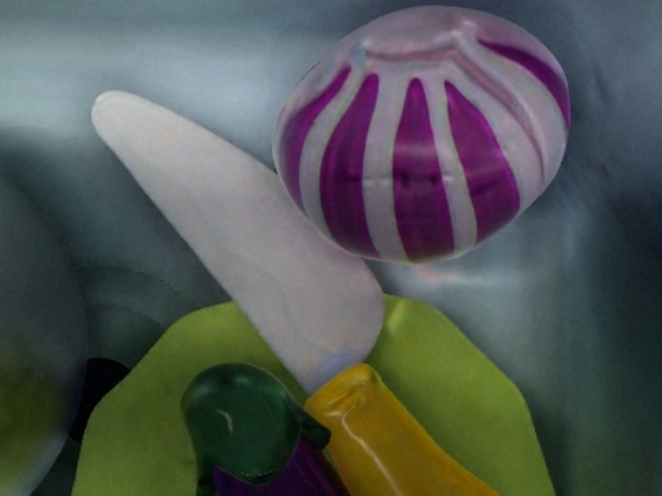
What's the camera depth reading for the knife at 312,295? Use a full sentence.
From the lens, the knife at 312,295 is about 16.7 cm away.
How far is the spot at pixel 85,11 from where the picture was taken? Use a full sentence.
The spot at pixel 85,11 sits 16.2 cm from the camera.
Has the spot at pixel 216,198 got more than 40 cm of space between it and the camera?
no
Camera-wise, the spot at pixel 153,198 or the spot at pixel 521,32, which is closer? Use a full sentence.
Between the spot at pixel 153,198 and the spot at pixel 521,32, the one more in the foreground is the spot at pixel 521,32.
Is the spot at pixel 502,43 farther from the camera than the spot at pixel 328,23?
no
Give the 3D distance separating the spot at pixel 257,331 and the knife at 312,295. Use a full sentence.
From the spot at pixel 257,331 to the knife at 312,295 it is 1.3 cm.
Tell me the distance from the camera to the spot at pixel 257,331. Use a full sentence.
The distance from the camera to the spot at pixel 257,331 comes out to 16.6 cm.
Judging from the image, how far is the spot at pixel 502,43 from the spot at pixel 521,32? Use a full sentence.
Taking depth into account, the spot at pixel 502,43 and the spot at pixel 521,32 are 0.9 cm apart.
